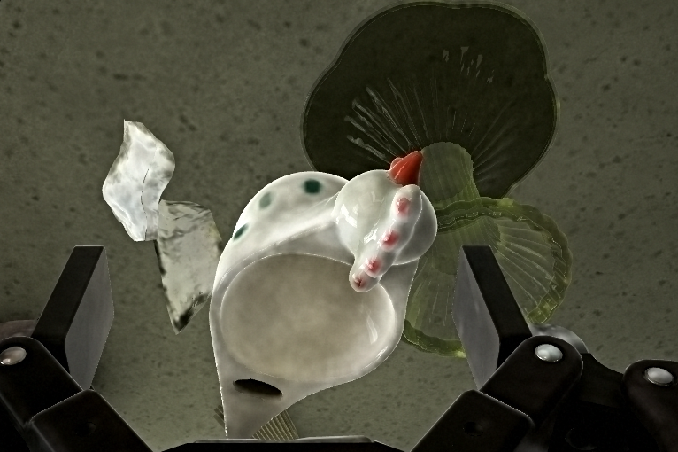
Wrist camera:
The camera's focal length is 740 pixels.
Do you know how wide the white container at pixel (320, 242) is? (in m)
0.05m
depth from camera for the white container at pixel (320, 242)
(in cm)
16cm
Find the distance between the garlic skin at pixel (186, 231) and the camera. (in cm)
20cm
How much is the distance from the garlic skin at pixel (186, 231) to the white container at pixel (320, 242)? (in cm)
5cm
